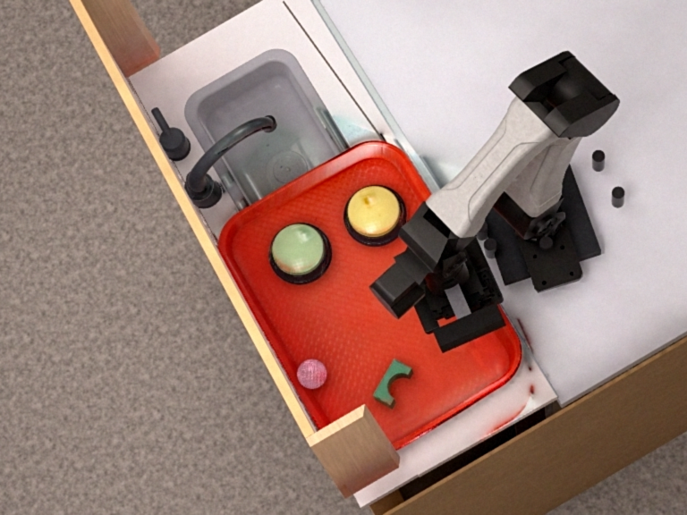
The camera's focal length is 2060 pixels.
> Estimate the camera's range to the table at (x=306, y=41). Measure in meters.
It's about 2.99 m away.
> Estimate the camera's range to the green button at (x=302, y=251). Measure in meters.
It's about 2.85 m away.
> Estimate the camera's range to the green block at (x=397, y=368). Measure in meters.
It's about 2.80 m away.
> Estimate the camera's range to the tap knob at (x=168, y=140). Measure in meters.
It's about 2.93 m away.
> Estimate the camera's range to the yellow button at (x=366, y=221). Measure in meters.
It's about 2.86 m away.
